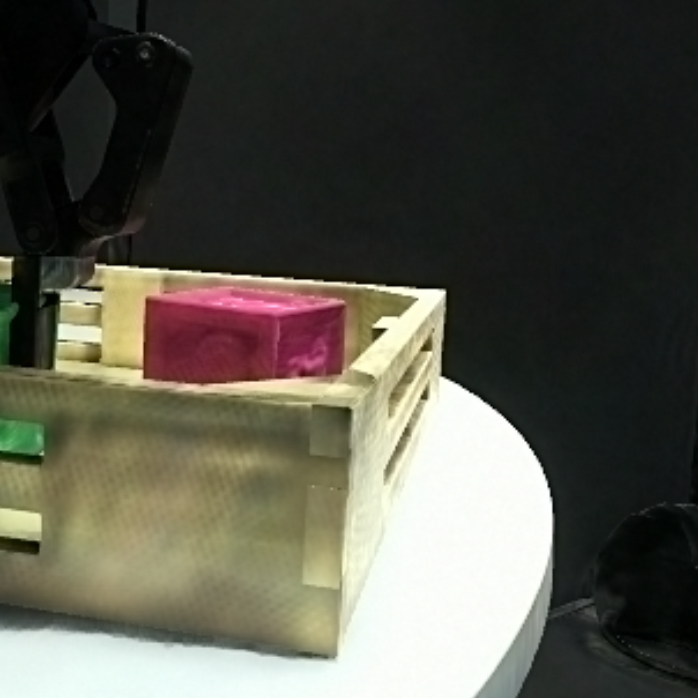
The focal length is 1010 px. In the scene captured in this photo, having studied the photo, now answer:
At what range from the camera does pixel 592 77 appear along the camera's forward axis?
75.24 inches

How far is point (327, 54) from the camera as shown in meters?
1.472

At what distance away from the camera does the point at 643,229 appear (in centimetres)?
210.0

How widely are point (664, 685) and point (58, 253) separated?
180.4 centimetres

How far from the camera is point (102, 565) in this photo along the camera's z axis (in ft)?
0.720

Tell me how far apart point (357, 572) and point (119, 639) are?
56mm

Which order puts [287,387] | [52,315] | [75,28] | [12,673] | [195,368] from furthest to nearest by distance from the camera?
1. [195,368]
2. [52,315]
3. [75,28]
4. [287,387]
5. [12,673]

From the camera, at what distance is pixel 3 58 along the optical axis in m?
0.273

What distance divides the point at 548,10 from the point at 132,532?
1.751 meters

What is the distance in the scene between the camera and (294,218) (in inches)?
58.25

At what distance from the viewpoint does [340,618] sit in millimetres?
214

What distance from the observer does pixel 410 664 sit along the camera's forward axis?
0.216 m

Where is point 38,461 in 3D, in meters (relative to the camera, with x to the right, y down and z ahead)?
(-0.069, 0.025, 0.222)

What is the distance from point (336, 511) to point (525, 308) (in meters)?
1.705

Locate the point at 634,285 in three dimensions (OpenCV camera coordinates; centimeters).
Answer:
(57.8, -13.1, 210.7)

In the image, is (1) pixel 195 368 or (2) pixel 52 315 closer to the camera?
(2) pixel 52 315

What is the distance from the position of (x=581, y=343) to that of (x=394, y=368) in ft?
5.867

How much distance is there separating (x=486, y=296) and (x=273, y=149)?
54.2 cm

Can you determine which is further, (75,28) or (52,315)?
(52,315)

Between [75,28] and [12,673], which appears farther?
[75,28]

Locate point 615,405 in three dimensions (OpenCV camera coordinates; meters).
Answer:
(0.542, 0.113, 2.126)

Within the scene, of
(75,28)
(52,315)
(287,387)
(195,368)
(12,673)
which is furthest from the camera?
(195,368)

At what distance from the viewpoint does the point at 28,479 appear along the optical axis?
0.220 metres
